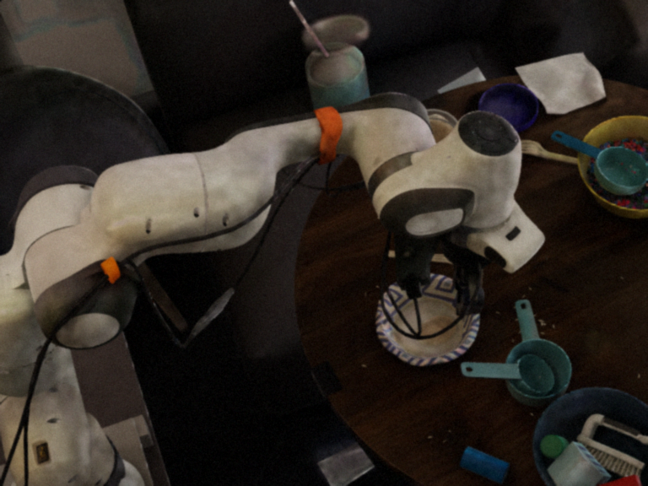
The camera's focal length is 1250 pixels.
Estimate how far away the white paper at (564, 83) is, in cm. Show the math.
Physical size ≈ 11.8 cm
Opposite edges: (532, 92), (600, 75)
Apparent size = √((600 - 532)² + (92 - 75)²) = 70 px
Depth = focal length × physical size / apparent size = 1250 × 11.8 / 70 = 210.7 cm
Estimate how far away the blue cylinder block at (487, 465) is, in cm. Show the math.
Physical size ≈ 6.3 cm
Opposite edges: (462, 455), (506, 474)
Apparent size = √((506 - 462)² + (474 - 455)²) = 48 px
Depth = focal length × physical size / apparent size = 1250 × 6.3 / 48 = 164.1 cm
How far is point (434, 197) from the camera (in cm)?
140.8
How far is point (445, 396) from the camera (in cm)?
174.1
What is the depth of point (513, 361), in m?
1.732
